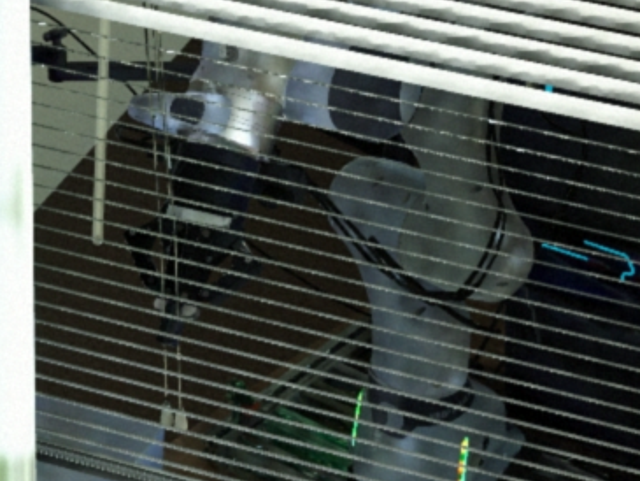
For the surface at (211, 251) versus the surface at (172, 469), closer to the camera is the surface at (211, 251).
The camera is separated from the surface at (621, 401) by 3.39 m.
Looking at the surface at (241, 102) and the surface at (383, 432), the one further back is the surface at (383, 432).
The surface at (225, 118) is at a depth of 2.47 m.
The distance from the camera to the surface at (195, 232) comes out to 2.49 m.
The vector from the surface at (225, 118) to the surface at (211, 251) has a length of 0.12 m.
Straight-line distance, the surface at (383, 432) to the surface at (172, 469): 0.30 m.
